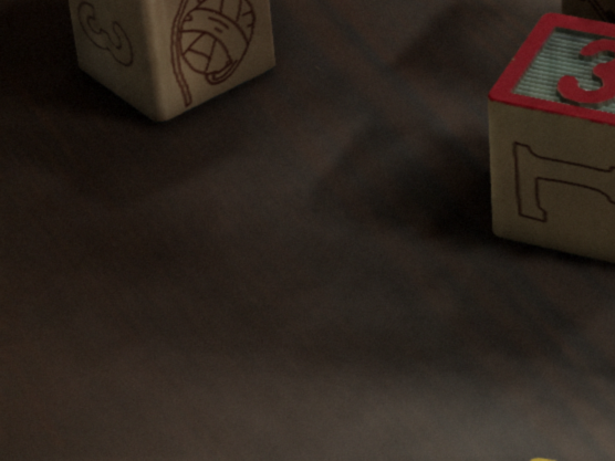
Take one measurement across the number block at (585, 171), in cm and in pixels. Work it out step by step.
Actual size ≈ 4.1 cm
Edge pixels: (570, 252), (613, 24)
Apparent size = √((613 − 570)² + (252 − 24)²) = 232 px
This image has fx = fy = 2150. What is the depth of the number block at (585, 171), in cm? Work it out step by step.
Depth = focal length × actual size ÷ apparent size = 2150 × 4.1 ÷ 232 = 38.0 cm
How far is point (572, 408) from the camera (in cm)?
34.6
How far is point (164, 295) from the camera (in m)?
0.375
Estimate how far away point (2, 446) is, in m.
0.346
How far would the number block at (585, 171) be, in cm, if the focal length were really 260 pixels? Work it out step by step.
Depth = focal length × actual size ÷ apparent size = 260 × 4.1 ÷ 232 = 4.6 cm
